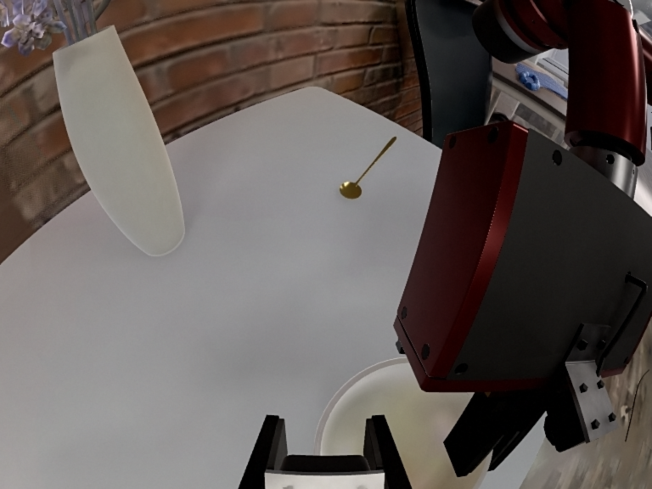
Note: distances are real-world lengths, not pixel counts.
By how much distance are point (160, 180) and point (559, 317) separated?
0.847 ft

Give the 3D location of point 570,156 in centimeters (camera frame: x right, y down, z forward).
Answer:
(7.1, -2.6, 5.8)

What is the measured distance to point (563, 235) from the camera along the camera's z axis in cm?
6.4

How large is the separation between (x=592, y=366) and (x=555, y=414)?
0.03 metres

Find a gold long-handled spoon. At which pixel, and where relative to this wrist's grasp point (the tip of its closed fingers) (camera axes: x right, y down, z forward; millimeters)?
[347, 187], offset (26, -170, 206)

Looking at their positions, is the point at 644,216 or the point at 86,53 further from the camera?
the point at 86,53

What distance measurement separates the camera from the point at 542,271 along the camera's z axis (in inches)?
2.62

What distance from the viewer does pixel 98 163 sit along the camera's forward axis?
0.15 meters

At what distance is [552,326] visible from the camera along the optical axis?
0.07m

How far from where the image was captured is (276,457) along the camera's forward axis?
0.314 ft

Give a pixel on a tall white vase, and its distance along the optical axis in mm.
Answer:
[149, 213], 202 mm

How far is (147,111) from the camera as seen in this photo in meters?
0.16

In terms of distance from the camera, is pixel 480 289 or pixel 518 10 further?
pixel 518 10

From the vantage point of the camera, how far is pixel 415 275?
10.5cm

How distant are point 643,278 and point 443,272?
0.364 ft

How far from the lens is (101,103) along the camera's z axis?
12.3 cm

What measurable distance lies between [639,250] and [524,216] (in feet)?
0.27

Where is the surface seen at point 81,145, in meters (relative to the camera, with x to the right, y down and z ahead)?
(-0.166, -0.067, 0.133)

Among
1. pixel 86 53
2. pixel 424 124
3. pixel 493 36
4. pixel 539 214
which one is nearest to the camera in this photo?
pixel 539 214
